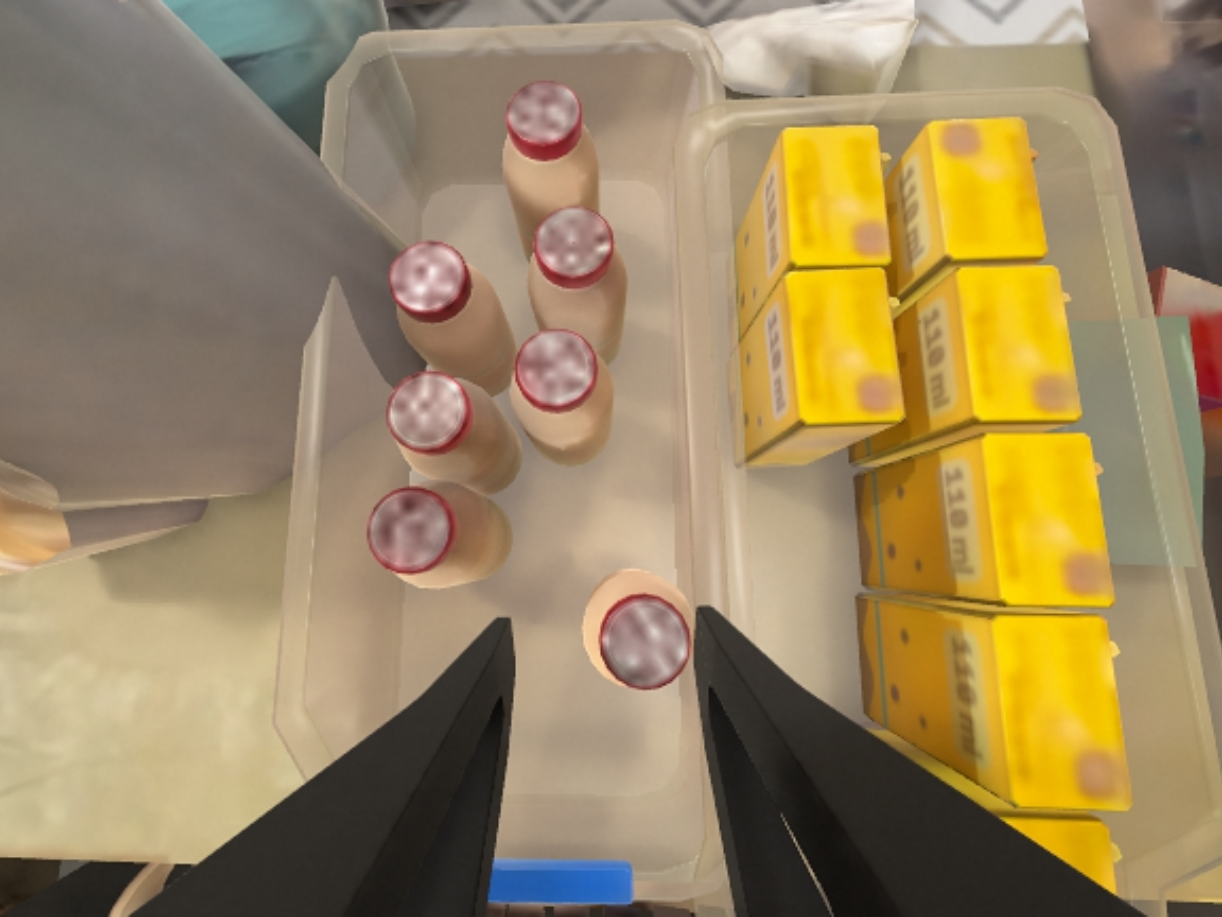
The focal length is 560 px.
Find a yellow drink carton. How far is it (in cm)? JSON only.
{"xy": [923, 682], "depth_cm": 18.1}
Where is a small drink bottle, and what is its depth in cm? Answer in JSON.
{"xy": [633, 608], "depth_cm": 15.7}
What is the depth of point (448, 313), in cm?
17.8
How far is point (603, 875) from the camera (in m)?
0.178
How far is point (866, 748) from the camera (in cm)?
6.0
